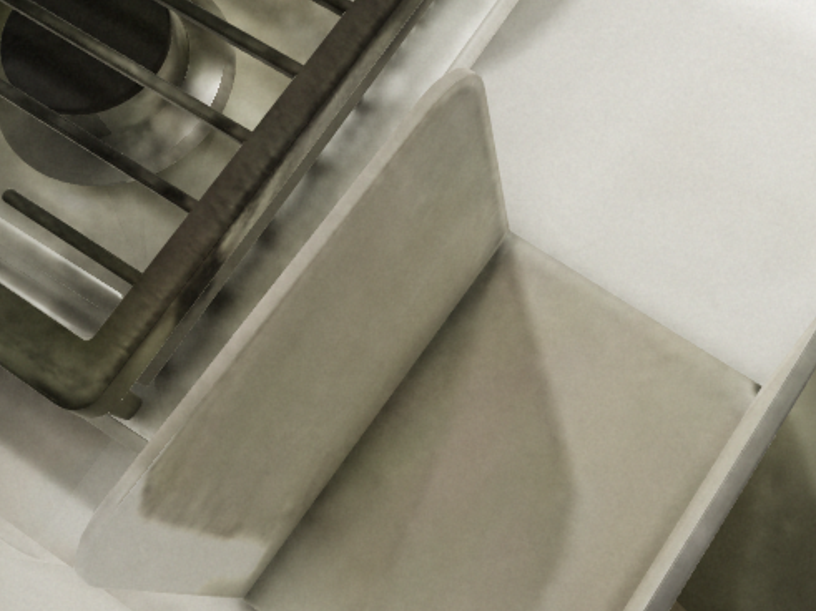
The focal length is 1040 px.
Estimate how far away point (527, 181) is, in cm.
44.4
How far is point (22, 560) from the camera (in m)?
0.36
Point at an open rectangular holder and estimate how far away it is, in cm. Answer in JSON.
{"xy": [421, 495], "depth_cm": 39.7}
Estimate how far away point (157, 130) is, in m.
0.47
